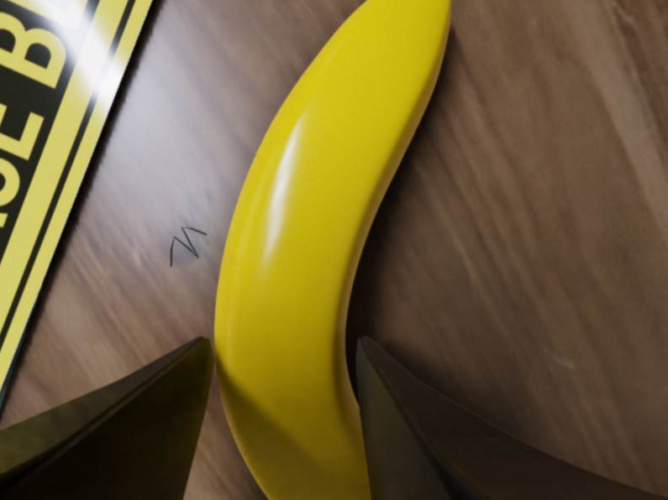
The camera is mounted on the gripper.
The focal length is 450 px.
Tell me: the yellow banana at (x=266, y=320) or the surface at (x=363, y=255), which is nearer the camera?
yellow banana at (x=266, y=320)

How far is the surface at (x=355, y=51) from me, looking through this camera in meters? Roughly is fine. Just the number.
0.10

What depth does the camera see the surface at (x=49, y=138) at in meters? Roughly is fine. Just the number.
0.12

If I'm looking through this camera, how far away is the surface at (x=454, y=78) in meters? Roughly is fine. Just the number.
0.13

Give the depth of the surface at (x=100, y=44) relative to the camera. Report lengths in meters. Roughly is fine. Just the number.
0.12

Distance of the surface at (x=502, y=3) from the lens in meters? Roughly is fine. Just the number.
0.13

